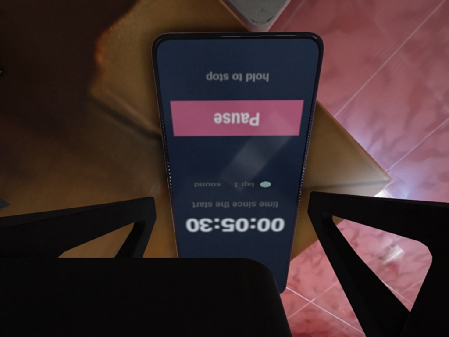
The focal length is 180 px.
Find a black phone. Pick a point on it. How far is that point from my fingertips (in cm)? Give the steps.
Where the fingertips would meet: at (232, 204), depth ≈ 10.8 cm
Black phone: at (242, 191), depth ≈ 10.7 cm
Ahead = object depth - fingertip depth = 10.7 - 10.8 = -0.1 cm
Right of the fingertips ≈ 0.6 cm
Down from the fingertips ≈ -0.7 cm
Distance = sqrt(ahead^2 + right^2 + down^2) = sqrt((-0.1)^2 + 0.6^2 + (-0.7)^2) = 0.9 cm
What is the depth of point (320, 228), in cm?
9.4
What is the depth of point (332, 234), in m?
0.09
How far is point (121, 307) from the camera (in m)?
0.02
